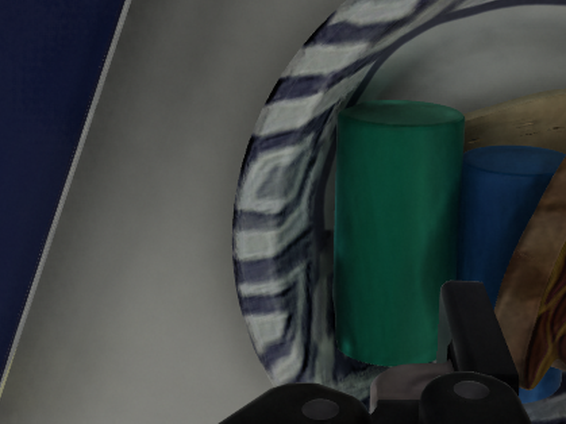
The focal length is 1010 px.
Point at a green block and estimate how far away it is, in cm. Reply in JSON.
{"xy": [395, 307], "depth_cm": 23.8}
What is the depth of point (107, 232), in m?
0.26
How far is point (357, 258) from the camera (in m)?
0.24
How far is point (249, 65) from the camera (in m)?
0.26
